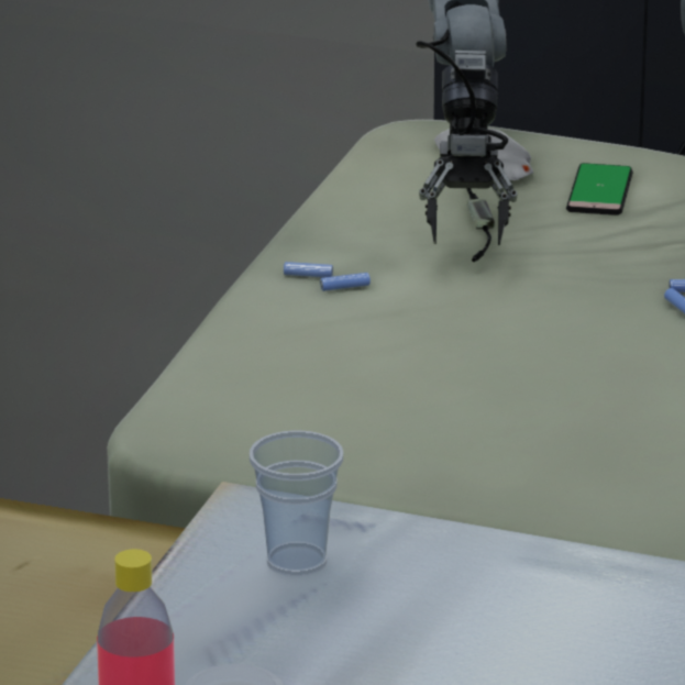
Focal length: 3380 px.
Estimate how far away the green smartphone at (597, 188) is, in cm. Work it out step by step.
Actual span ≈ 8.0 cm
Edge pixels: (571, 186), (627, 191)
Span in pixels = √((627 - 571)² + (191 - 186)²) = 56 px
Distance = focal length · actual span / span in pixels = 3380 · 8.0 / 56 = 482.9 cm
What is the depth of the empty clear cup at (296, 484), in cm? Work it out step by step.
Actual span ≈ 14.3 cm
Edge pixels: (296, 431), (296, 576)
Span in pixels = 576 - 431 = 145 px
Distance = focal length · actual span / span in pixels = 3380 · 14.3 / 145 = 333.3 cm
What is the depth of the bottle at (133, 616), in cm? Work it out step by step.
Actual span ≈ 5.8 cm
Edge pixels: (101, 616), (169, 616)
Span in pixels = 169 - 101 = 68 px
Distance = focal length · actual span / span in pixels = 3380 · 5.8 / 68 = 288.3 cm
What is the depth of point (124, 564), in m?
2.855
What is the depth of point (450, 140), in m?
4.524
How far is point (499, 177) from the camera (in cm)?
454.3
